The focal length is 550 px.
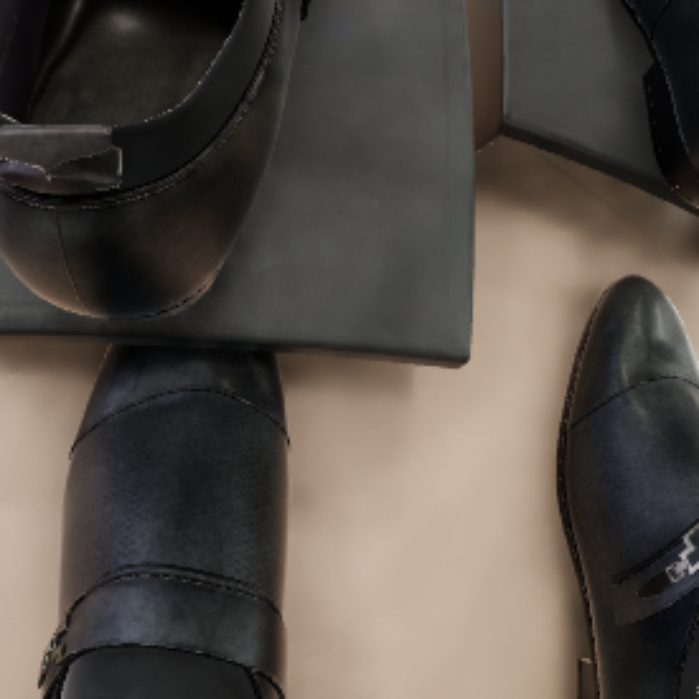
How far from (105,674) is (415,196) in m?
0.184

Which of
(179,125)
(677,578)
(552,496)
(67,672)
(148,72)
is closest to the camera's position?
(179,125)

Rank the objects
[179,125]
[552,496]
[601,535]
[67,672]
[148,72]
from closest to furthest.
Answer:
[179,125]
[67,672]
[148,72]
[601,535]
[552,496]

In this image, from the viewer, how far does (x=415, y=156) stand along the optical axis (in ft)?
0.653

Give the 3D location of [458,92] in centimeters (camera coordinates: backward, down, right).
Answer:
(-20.6, -10.5, 4.5)

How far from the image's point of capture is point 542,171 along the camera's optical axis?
1.084ft

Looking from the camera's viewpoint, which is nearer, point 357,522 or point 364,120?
point 364,120

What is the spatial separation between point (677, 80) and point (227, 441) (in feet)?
0.908

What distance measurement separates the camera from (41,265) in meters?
0.099

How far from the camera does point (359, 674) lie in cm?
21.4

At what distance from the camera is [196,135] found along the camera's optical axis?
94 mm

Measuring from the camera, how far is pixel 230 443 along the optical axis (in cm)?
18.1

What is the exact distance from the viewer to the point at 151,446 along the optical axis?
0.580 ft

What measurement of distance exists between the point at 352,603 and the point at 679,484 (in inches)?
6.16

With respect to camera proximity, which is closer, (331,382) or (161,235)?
(161,235)

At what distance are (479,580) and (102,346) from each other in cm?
20.8

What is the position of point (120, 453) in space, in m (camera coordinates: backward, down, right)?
(-0.176, 0.034, -0.079)

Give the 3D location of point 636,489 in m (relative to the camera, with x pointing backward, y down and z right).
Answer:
(-0.220, 0.056, 0.131)

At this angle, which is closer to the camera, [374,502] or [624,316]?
[374,502]

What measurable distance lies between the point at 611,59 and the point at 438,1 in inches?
4.74

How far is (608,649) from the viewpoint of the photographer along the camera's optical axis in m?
0.203

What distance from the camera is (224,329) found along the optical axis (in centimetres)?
18.0

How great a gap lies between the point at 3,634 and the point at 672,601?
11.31 inches
